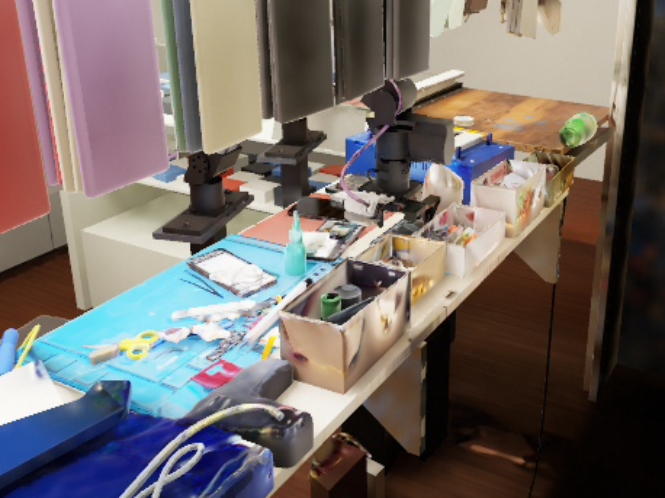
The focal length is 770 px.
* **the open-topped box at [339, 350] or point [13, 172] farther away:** The open-topped box at [339, 350].
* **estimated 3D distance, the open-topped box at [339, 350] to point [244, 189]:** 1.49 metres.
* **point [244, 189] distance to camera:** 2.37 metres.
